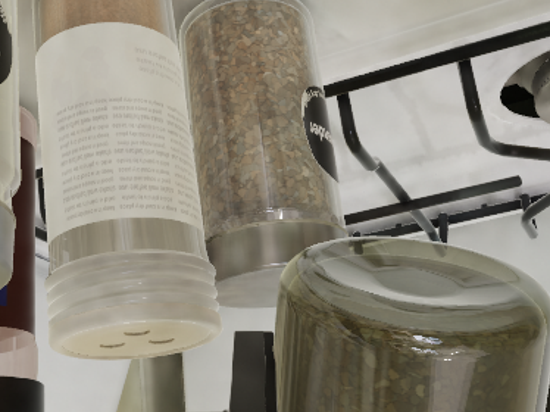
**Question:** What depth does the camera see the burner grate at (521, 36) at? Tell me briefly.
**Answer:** 16.1 inches, roughly.

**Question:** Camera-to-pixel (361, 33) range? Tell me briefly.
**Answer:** 12.5 inches or so.

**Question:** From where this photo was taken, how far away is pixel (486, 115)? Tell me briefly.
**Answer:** 21.3 inches from the camera.

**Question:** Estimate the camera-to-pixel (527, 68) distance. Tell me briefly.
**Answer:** The camera is 19.9 inches from pixel (527, 68).

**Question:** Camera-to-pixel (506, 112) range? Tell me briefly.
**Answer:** It's about 21.1 inches away.

